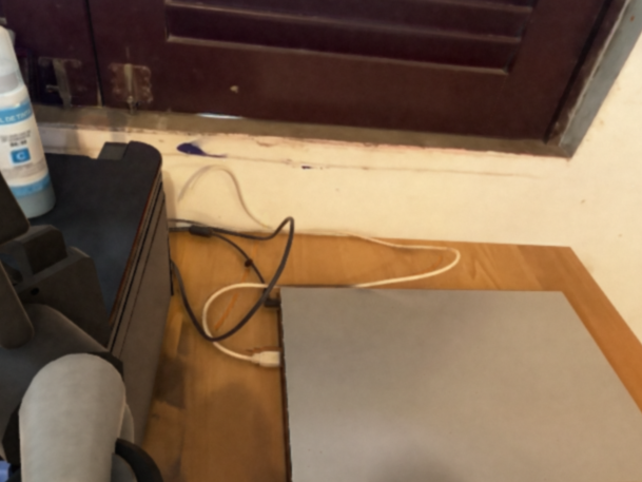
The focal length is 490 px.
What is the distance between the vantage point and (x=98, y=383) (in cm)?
19.5

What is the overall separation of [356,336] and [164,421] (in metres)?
0.209

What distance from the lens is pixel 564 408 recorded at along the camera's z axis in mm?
495

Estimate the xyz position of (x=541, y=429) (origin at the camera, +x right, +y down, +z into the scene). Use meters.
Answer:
(0.213, 0.182, 0.473)

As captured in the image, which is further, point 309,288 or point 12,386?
point 309,288

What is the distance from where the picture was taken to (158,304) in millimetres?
483

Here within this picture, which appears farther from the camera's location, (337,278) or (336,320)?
(337,278)

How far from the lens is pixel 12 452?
0.200 meters

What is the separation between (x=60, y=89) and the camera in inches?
22.26

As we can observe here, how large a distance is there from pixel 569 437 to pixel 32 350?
469mm

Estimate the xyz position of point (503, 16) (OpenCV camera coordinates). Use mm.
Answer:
(214, -263, 579)

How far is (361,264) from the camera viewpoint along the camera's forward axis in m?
0.660

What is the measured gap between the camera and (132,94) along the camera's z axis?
57.8cm

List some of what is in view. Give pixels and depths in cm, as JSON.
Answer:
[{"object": "silver laptop", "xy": [487, 405], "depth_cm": 48.7}]

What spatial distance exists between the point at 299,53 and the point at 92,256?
353 millimetres

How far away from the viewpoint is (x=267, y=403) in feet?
1.581

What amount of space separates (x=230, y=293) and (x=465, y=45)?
412mm

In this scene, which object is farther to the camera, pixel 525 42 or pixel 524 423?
pixel 525 42
